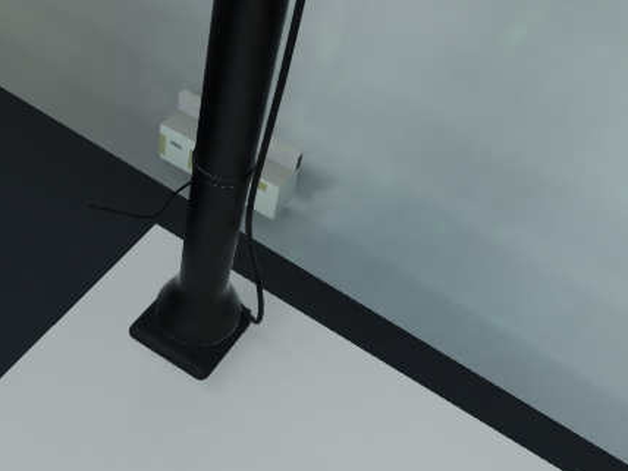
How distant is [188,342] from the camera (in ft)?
1.581

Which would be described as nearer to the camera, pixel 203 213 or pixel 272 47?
pixel 272 47

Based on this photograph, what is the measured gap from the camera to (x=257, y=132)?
363 millimetres

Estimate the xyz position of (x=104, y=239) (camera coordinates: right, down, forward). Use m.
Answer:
(-0.431, 0.009, 1.460)

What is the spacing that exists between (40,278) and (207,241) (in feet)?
3.485

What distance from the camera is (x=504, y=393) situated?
1432 millimetres

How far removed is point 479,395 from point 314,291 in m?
0.403

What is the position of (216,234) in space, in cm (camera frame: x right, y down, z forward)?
(-5.7, -0.1, 41.4)

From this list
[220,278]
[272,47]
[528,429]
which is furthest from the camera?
[528,429]

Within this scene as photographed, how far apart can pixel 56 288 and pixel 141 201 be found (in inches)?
10.96

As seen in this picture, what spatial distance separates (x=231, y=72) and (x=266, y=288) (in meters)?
1.162

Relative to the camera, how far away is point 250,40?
12.27 inches

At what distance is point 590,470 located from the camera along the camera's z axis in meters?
1.362

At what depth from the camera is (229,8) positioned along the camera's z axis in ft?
0.992

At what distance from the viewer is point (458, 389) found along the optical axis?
1.415 metres

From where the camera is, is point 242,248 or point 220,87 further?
point 242,248

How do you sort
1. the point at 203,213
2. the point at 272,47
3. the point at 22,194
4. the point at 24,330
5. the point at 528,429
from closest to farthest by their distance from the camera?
the point at 272,47 → the point at 203,213 → the point at 24,330 → the point at 528,429 → the point at 22,194

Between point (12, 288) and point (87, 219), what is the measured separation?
0.216 metres

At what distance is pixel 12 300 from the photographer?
4.359ft

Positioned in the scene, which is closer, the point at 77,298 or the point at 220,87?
the point at 220,87

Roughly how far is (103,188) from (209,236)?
3.942 ft

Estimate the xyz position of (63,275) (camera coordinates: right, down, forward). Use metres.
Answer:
(-0.489, 0.078, 1.386)

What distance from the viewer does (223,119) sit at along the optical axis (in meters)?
0.347
